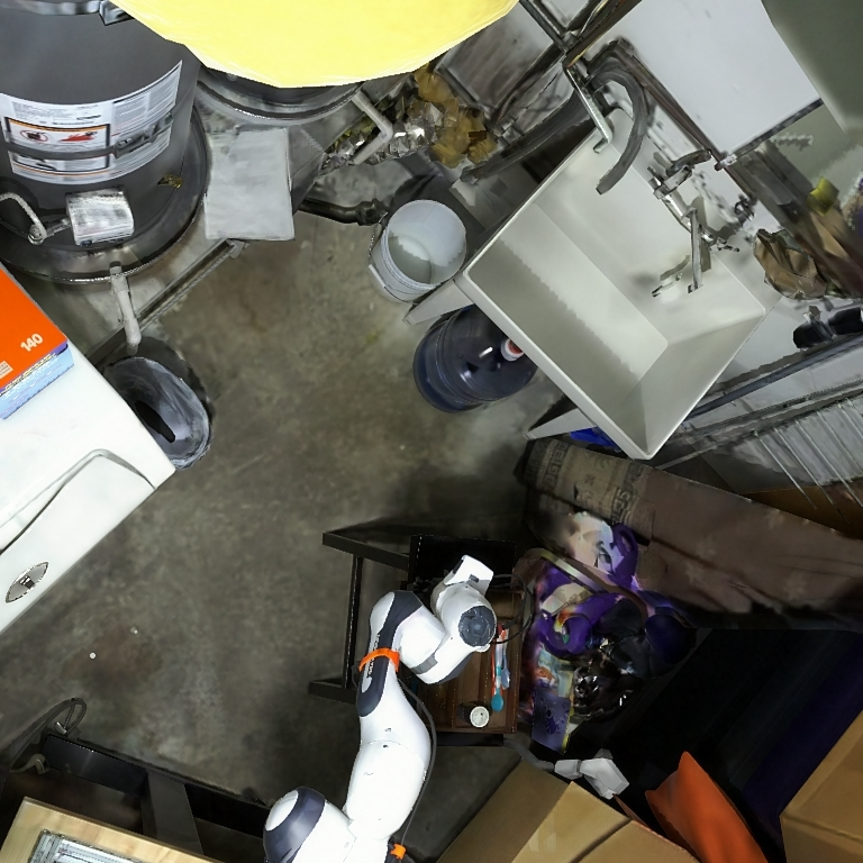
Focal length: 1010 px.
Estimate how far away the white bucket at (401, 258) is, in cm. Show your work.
Real size ≈ 32.9 cm
Opposite edges: (371, 283), (456, 214)
Size in pixels = √((456 - 371)² + (283 - 214)²) = 109 px
Depth = focal length · real size / size in pixels = 1010 · 32.9 / 109 = 304.9 cm
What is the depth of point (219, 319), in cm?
282.5
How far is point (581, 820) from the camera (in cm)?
210.5
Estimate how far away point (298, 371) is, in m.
2.877
